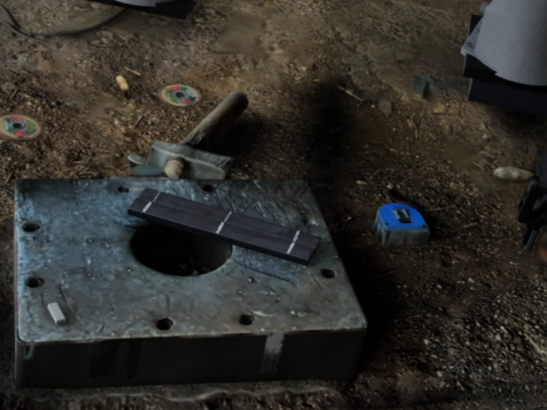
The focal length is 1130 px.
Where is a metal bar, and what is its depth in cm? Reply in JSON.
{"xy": [262, 243], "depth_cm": 124.7}
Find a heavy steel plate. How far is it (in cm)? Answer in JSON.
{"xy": [165, 329], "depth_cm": 113.7}
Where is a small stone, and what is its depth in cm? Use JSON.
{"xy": [512, 174], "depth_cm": 157.6}
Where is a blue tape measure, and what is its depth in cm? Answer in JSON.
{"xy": [393, 224], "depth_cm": 140.9}
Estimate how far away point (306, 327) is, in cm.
115.3
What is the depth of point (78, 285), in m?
1.16
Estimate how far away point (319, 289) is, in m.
1.21
